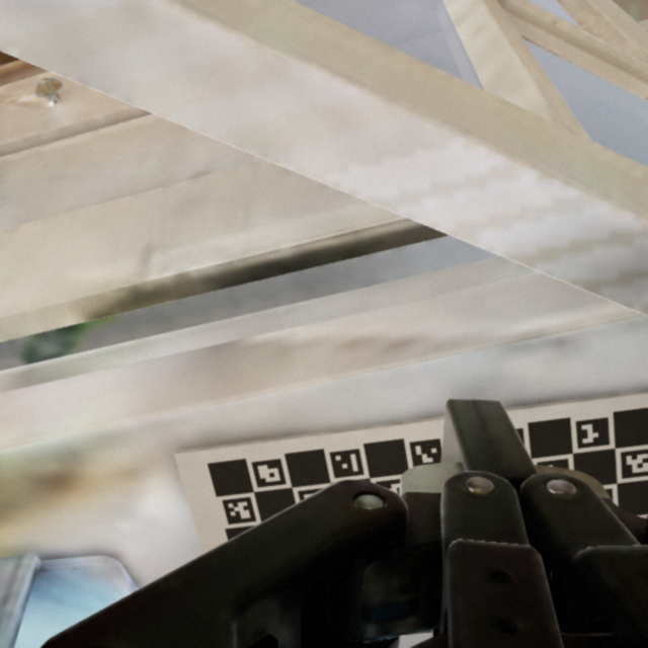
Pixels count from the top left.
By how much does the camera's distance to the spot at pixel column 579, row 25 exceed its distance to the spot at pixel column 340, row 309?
4 inches.
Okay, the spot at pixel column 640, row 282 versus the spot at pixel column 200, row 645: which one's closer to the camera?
The spot at pixel column 200, row 645.
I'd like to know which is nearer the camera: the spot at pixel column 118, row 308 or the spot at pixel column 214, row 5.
The spot at pixel column 214, row 5.
